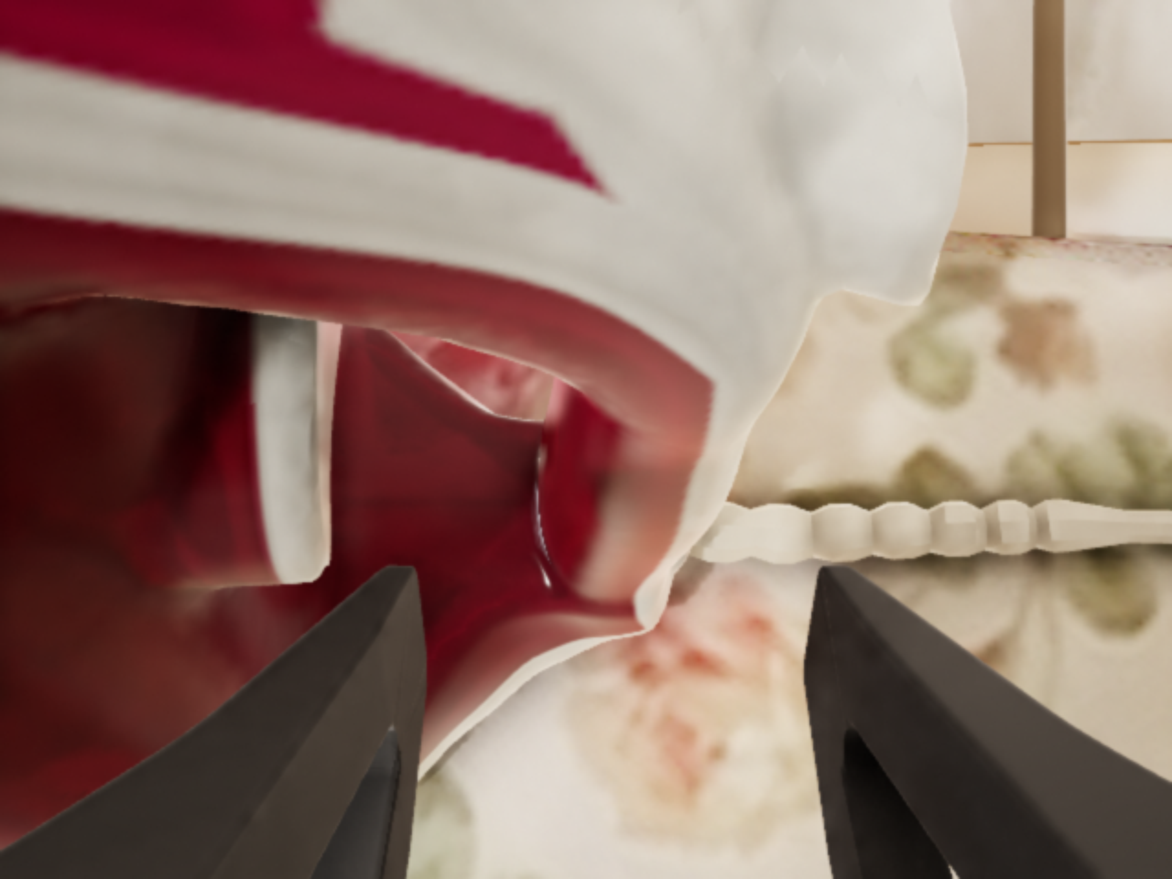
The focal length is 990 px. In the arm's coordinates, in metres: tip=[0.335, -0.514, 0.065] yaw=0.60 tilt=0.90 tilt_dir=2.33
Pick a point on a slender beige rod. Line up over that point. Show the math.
Slender beige rod: pixel (1074, 524)
Spot straight below the gripper: (708, 700)
Error right in the image ≈ 0.069 m
Error up in the image ≈ 0.029 m
Image right, in the arm's axes = (cos(yaw), sin(yaw)) = (cos(0.60), sin(0.60)) = (0.825, 0.565)
Image up, in the arm's axes = (-sin(yaw), cos(yaw)) = (-0.565, 0.825)
Move = error right × image right + error up × image up = 0.069 × (0.825, 0.565) + 0.029 × (-0.565, 0.825) = (0.041, 0.063) m
New position = tip + move = (0.335, -0.514) + (0.041, 0.063) = (0.376, -0.451) m
Distance to move = √(0.041² + 0.063²) = 0.075 m
Already lined up (within 0.02 m)? 0.075 ≥ 0.02, so no
